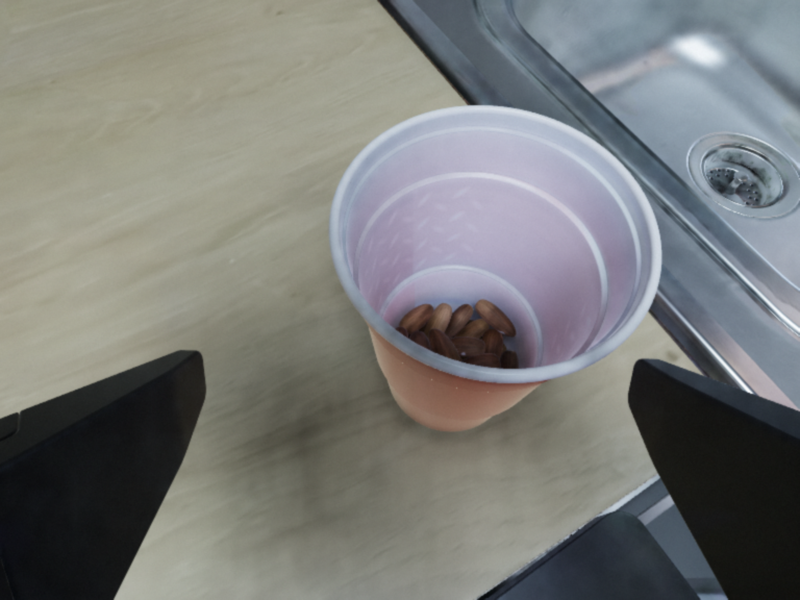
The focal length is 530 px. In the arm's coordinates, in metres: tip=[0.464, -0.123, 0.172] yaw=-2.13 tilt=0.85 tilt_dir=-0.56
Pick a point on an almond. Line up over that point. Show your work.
Almond: pixel (505, 327)
Going straight down, the gripper lands at: (398, 489)
Gap right in the image ≈ 0.047 m
Gap up in the image ≈ 0.066 m
Image right, in the arm's axes = (cos(yaw), sin(yaw)) = (cos(-2.13), sin(-2.13)) = (-0.531, -0.848)
Image up, in the arm's axes = (-sin(yaw), cos(yaw)) = (0.848, -0.531)
Move = gap right × image right + gap up × image up = 0.047 × (-0.531, -0.848) + 0.066 × (0.848, -0.531) = (0.031, -0.075) m
Goal = tip + move = (0.464, -0.123) + (0.031, -0.075) = (0.495, -0.198) m
Distance to move = √(0.031² + (-0.075)²) = 0.081 m
Already lined up (within 0.02 m)? 0.081 ≥ 0.02, so no
